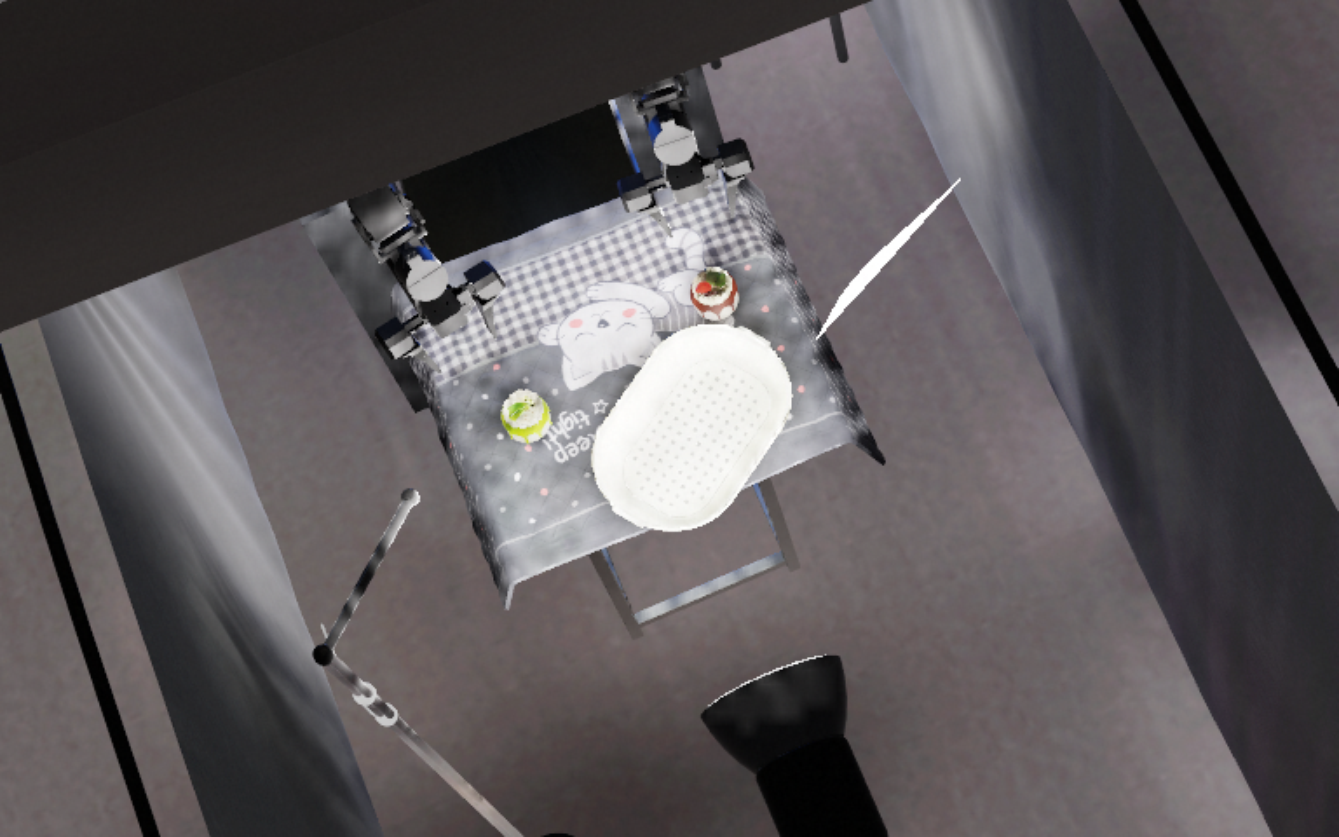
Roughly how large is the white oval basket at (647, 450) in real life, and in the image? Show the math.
True size ≈ 31.9 cm
Opposite edges: (628, 519), (754, 334)
Size in pixels = √((754 − 628)² + (519 − 334)²) = 224 px
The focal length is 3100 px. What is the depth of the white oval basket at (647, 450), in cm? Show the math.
Distance = focal length × true size ÷ size in pixels = 3100 × 31.9 ÷ 224 = 441.5 cm
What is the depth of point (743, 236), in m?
4.473
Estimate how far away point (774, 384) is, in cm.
436.7
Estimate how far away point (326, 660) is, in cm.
376.6
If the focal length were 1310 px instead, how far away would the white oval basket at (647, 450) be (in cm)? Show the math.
Distance = focal length × true size ÷ size in pixels = 1310 × 31.9 ÷ 224 = 186.6 cm
